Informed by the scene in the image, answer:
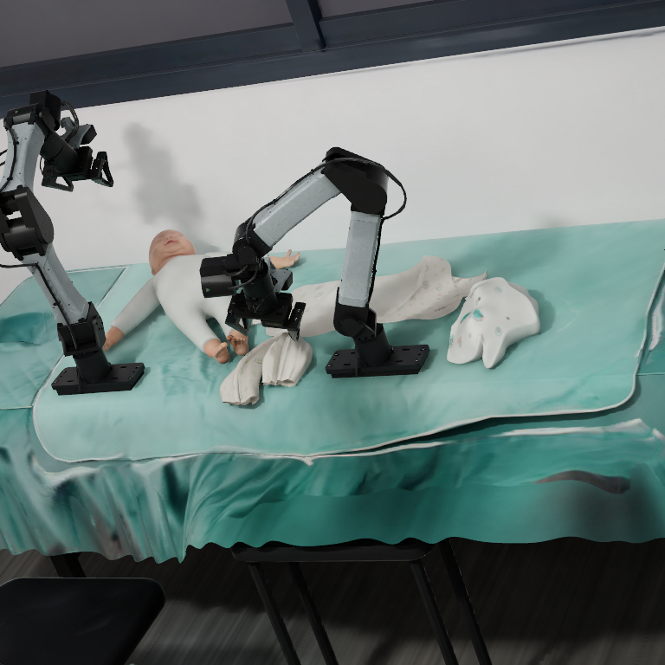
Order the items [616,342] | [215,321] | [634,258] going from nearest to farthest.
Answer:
1. [616,342]
2. [634,258]
3. [215,321]

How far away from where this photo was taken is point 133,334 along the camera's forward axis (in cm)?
416.2

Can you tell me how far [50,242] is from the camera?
3793mm

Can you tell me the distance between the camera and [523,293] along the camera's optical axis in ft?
12.169

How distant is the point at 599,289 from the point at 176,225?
113.9 cm

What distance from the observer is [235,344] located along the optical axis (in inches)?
153.92

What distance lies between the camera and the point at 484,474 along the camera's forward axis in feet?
11.563

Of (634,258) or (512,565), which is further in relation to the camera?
(512,565)

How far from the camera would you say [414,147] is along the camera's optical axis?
409.0 cm

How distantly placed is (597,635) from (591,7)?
124.9cm

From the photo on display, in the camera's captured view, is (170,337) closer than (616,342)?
No

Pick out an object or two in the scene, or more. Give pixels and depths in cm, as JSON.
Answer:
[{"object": "crumpled white cloth", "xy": [289, 356], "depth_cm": 378.1}]

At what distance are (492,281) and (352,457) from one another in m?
0.425

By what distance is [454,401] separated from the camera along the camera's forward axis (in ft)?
11.705

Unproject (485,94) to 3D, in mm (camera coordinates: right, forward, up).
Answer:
(310, 3957, 483)

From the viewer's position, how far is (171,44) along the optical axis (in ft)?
13.730

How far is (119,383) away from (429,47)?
0.924 meters

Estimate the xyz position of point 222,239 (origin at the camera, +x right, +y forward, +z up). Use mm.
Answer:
(-248, 4414, 211)
